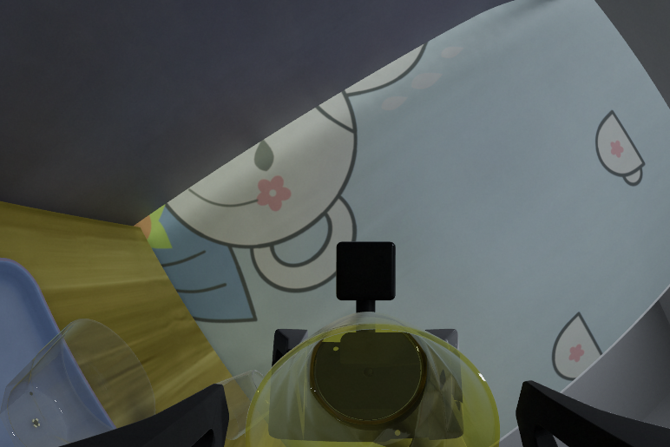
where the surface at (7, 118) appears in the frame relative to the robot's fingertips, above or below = above
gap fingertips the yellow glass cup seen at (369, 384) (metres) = 0.081
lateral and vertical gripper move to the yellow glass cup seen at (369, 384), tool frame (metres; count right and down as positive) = [0.001, 0.045]
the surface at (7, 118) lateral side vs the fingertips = left
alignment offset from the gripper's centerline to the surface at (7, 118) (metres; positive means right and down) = [-0.268, -0.087]
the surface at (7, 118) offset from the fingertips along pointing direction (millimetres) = 148
